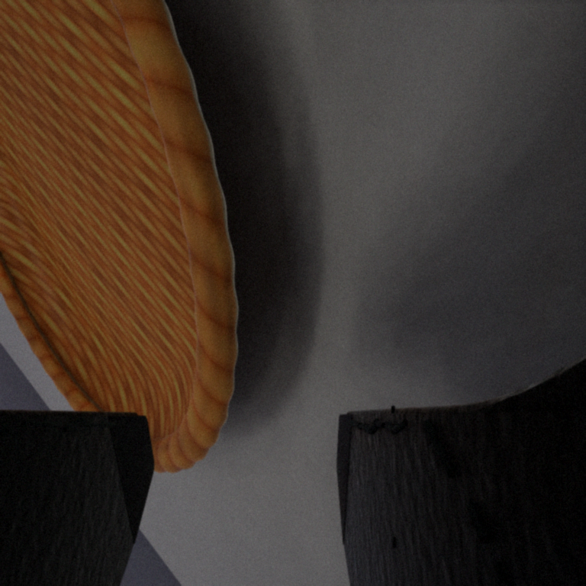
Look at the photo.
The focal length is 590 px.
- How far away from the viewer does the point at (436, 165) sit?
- 9.3 cm
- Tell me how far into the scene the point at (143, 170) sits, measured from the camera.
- 14.4 cm
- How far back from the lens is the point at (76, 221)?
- 19.0 cm
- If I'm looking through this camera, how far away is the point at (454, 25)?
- 8.3 cm
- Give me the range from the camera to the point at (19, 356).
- 37.8 cm
